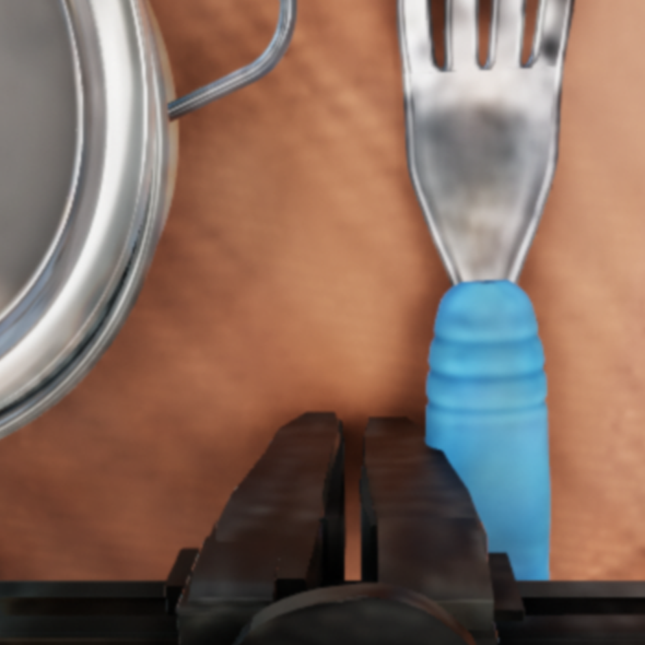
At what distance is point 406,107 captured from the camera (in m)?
0.106

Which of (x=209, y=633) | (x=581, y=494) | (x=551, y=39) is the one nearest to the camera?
(x=209, y=633)

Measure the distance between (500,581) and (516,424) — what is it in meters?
0.028

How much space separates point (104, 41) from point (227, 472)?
8.1 cm

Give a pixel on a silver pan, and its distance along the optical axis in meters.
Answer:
(26, 410), 0.095 meters

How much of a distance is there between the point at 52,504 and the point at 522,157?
11.1 centimetres

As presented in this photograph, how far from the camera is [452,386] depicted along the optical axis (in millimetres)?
106

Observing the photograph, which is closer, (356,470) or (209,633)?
(209,633)

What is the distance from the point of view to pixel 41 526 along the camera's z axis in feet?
0.448

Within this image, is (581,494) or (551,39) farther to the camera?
(581,494)

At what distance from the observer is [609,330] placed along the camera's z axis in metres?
0.116

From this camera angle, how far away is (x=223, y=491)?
0.431ft

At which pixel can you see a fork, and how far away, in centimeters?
[461, 120], 10.5 centimeters

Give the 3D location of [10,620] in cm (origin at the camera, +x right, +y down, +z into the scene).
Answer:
(-4.0, 3.8, 8.7)

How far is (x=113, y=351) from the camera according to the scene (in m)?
0.125

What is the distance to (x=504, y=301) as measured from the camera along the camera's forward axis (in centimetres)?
10.5

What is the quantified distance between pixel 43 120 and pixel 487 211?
6.6cm

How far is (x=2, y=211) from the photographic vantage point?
0.286 ft

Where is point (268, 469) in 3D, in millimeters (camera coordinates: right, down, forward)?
(-8, 23, 103)
